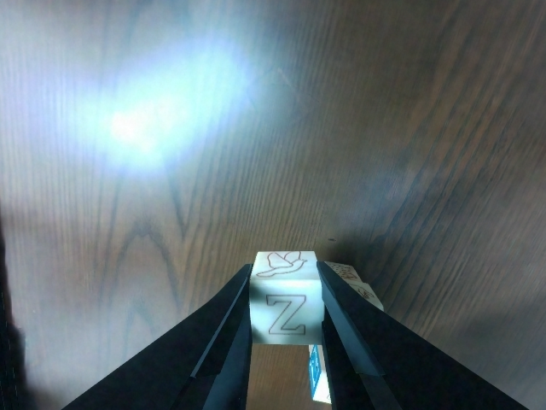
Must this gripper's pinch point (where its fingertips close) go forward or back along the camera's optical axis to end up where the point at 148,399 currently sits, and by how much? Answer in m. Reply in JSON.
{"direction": "back", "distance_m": 0.065}

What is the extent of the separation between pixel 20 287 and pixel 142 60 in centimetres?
28.8

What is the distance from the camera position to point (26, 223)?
0.209 metres

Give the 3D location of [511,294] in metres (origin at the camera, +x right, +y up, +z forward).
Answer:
(0.232, -0.087, 0.187)

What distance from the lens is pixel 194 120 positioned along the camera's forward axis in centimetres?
17.4

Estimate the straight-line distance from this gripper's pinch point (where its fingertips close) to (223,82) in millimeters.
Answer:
160

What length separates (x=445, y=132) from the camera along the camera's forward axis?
16.1cm

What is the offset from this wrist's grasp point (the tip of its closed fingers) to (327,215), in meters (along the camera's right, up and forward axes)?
(0.045, 0.023, 0.088)

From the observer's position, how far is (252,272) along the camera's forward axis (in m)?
0.084

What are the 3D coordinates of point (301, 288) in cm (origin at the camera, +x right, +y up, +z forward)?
(1.1, -3.2, 7.5)

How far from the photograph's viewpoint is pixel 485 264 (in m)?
0.183

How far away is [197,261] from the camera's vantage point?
20.5 centimetres

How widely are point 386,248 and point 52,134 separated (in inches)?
13.12

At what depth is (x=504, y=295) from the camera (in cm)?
18.8

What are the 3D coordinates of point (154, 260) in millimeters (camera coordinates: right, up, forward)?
(-124, -58, 208)

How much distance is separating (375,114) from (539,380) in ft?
1.091

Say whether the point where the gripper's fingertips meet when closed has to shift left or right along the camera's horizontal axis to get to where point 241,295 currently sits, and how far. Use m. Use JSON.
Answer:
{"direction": "left", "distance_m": 0.016}

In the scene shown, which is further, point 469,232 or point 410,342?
point 469,232

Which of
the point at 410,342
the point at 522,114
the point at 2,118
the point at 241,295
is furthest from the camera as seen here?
the point at 2,118

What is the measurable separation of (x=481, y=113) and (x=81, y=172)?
35.8 centimetres

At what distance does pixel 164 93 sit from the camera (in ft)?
0.560

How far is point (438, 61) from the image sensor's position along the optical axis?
15.1cm

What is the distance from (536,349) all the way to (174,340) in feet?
1.156

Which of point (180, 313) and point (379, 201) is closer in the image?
point (379, 201)

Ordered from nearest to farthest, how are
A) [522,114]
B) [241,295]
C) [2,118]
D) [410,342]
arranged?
[410,342]
[241,295]
[522,114]
[2,118]

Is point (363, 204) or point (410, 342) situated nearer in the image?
point (410, 342)

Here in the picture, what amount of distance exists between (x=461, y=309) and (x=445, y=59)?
22.9cm
